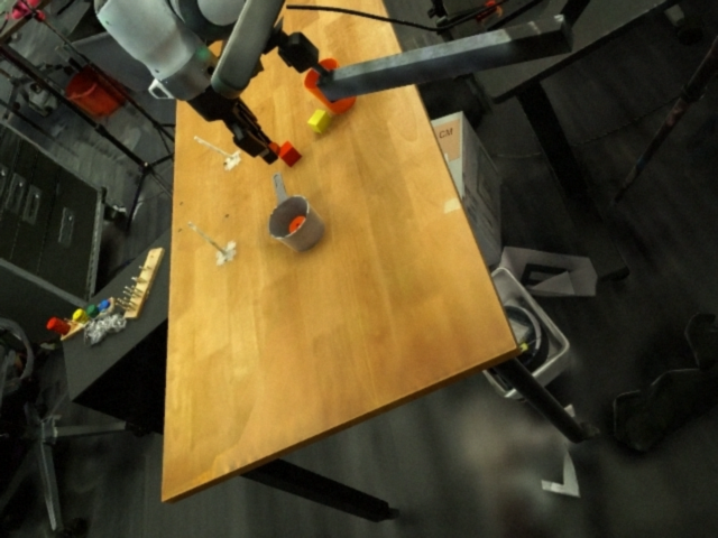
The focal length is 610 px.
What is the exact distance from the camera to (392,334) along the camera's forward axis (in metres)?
0.871

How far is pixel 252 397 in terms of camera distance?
95.6 cm

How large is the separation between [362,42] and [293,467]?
880mm

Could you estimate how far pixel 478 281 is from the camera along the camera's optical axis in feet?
2.744

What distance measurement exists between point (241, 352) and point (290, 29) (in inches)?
33.32

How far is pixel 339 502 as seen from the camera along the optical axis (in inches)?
51.41

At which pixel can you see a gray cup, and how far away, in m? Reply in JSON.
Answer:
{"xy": [281, 216], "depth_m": 1.069}

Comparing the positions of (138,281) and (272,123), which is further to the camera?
(138,281)

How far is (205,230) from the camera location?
1.247 meters

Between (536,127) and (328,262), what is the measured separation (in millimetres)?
638

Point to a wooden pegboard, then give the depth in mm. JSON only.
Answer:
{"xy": [144, 291], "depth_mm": 1679}

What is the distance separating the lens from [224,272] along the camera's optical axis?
1146mm

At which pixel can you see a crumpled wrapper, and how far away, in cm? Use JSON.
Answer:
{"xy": [97, 331], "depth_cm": 168.3}

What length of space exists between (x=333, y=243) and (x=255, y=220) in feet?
0.730

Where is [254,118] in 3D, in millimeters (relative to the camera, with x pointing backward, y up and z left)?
(-1014, 251, 175)

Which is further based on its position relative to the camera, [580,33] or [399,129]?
[399,129]

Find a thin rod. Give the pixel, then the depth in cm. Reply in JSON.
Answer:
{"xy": [224, 253], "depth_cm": 116.3}

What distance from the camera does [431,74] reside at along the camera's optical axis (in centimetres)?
58.2

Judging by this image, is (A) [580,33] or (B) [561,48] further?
(A) [580,33]

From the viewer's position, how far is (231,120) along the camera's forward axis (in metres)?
0.949

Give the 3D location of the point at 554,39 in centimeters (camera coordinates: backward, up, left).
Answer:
(-50.0, 18.8, -16.1)
